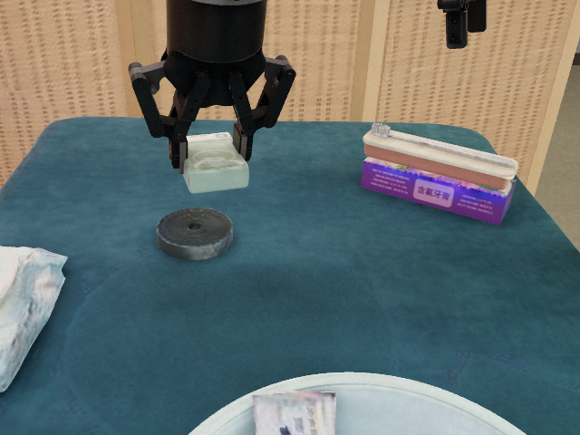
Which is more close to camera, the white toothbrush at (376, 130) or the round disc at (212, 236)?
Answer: the round disc
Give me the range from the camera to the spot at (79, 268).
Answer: 63.8 cm
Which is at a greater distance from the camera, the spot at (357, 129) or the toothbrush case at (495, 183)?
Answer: the spot at (357, 129)
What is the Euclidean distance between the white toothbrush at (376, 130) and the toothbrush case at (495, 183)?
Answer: 16.6 cm
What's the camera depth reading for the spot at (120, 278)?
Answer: 62.6 cm
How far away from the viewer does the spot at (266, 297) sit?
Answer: 61.0 cm
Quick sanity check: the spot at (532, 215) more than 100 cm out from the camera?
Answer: no
